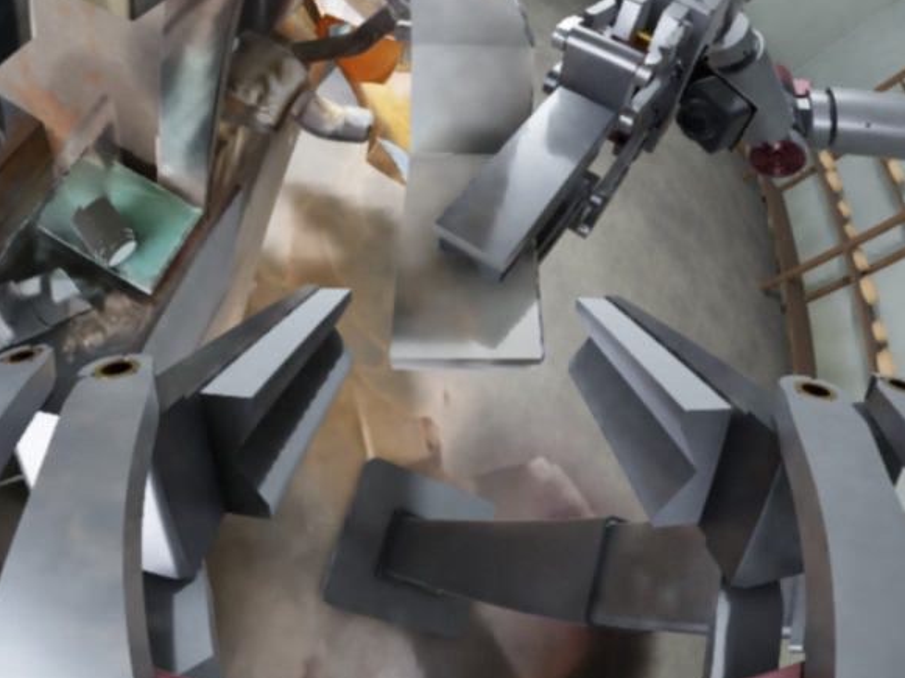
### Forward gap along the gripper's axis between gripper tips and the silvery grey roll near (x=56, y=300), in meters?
0.130 meters

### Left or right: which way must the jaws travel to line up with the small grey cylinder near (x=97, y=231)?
left

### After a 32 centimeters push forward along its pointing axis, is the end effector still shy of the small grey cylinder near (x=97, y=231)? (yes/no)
no

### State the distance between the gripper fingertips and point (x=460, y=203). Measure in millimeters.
31 millimeters

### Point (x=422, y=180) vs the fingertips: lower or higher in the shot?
higher

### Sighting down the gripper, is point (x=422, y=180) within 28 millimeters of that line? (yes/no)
no

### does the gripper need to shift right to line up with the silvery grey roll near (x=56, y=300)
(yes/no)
no

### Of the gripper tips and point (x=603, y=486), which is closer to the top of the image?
the gripper tips

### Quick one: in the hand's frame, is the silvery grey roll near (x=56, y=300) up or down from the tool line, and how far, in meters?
0.021 meters down

